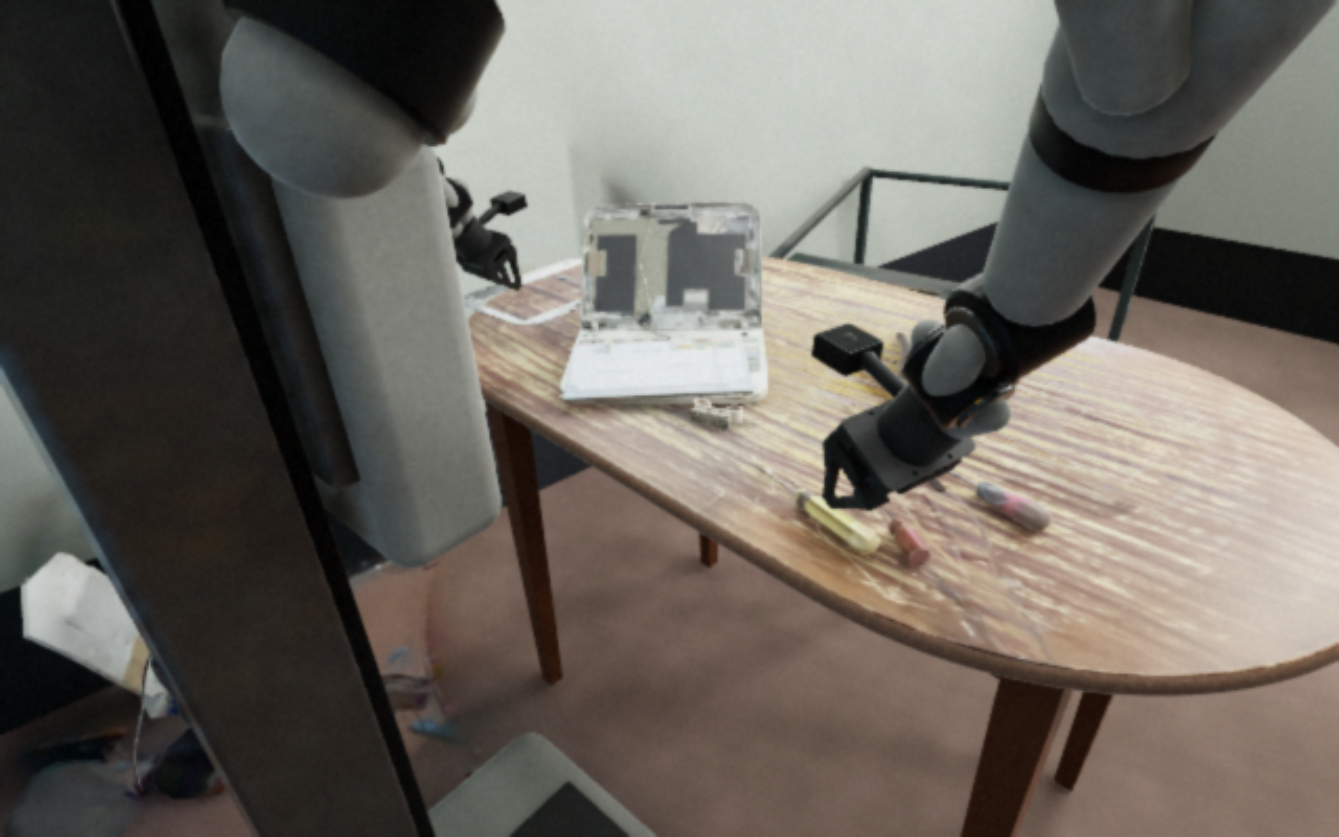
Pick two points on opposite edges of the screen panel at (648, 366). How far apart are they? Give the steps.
Real size ≈ 23.1 cm
Opposite edges: (569, 370), (746, 363)
Size in the image = √((746 - 569)² + (370 - 363)²) = 177 px
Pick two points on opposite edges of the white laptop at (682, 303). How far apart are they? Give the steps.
Real size ≈ 26.3 cm
Opposite edges: (580, 303), (761, 303)
Size in the image = 761 - 580 = 181 px
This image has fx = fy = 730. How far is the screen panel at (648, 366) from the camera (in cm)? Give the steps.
Distance from the camera = focal length × real size / size in the image = 730 × 23.1 / 177 = 95.3 cm
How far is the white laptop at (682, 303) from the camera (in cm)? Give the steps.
Distance from the camera = focal length × real size / size in the image = 730 × 26.3 / 181 = 106.1 cm
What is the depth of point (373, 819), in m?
0.59
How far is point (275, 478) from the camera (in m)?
0.44
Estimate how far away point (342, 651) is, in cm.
52.0
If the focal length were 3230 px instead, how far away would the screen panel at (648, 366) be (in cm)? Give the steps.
Distance from the camera = focal length × real size / size in the image = 3230 × 23.1 / 177 = 421.5 cm
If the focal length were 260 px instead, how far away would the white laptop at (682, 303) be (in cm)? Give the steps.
Distance from the camera = focal length × real size / size in the image = 260 × 26.3 / 181 = 37.8 cm
